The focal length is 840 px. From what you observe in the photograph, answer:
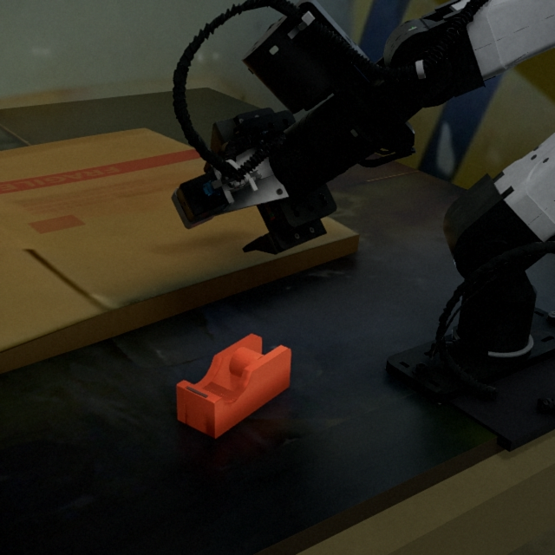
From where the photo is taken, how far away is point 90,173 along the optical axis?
3.466ft

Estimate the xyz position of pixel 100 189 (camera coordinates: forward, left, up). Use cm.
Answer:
(100.3, 21.3, 10.6)

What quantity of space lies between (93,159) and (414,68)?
622mm

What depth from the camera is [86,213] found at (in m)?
0.929

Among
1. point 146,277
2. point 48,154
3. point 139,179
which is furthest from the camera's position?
point 48,154

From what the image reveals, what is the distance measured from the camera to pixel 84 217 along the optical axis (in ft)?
3.019

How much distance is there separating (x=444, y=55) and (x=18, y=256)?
1.508 ft

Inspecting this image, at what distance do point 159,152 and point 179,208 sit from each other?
48.7 cm

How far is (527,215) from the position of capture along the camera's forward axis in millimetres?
663

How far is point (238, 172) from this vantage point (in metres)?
0.646

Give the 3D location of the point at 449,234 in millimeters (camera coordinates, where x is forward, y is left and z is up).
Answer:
(705, -145, 36)

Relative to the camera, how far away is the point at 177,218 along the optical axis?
3.077ft

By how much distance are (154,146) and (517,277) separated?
65.4 centimetres

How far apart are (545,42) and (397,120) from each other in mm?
122

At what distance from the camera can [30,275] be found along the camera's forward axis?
2.602ft

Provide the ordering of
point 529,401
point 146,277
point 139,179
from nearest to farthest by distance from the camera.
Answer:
point 529,401, point 146,277, point 139,179

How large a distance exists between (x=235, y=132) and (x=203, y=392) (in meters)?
0.233

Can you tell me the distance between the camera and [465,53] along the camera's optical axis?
24.21 inches

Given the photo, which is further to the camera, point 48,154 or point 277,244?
point 48,154

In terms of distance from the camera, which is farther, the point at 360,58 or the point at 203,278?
the point at 203,278

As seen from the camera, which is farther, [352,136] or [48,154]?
[48,154]

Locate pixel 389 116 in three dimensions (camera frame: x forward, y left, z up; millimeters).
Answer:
(652, -88, 126)

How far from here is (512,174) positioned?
684 millimetres
